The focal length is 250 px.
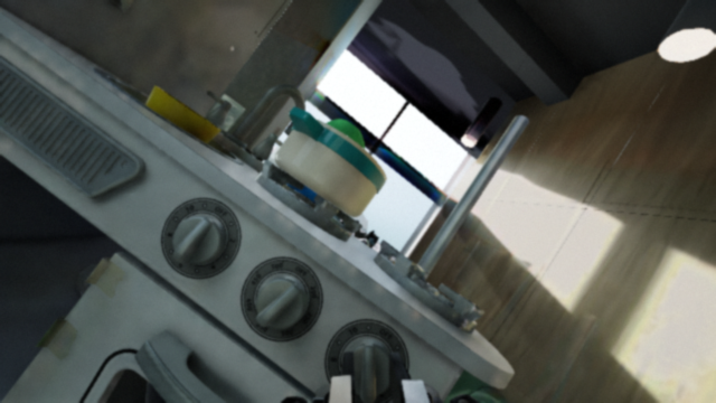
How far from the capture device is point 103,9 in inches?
11.14

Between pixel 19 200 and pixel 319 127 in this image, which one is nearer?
pixel 319 127

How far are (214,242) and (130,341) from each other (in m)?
0.09

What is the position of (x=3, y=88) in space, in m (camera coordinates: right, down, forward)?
(-0.273, -0.087, 0.194)

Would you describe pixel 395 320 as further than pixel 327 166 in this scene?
No

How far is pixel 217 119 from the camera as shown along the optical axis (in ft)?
1.37

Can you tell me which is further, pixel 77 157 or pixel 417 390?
pixel 77 157

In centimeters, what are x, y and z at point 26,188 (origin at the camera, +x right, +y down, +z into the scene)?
(-42.3, -1.6, 32.1)

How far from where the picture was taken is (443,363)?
177 millimetres

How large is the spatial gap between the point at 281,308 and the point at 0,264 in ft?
1.34

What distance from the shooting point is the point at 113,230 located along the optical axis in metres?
0.19

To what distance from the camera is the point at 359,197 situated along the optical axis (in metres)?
0.26

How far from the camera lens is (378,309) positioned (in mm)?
180

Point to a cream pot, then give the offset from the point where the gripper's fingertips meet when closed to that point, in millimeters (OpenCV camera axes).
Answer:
(328, 171), offset (-37, -132, 78)

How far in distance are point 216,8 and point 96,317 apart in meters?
0.44

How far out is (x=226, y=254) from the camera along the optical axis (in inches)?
7.26

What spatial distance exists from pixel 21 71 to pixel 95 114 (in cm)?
7.0

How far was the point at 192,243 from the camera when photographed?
0.555 feet
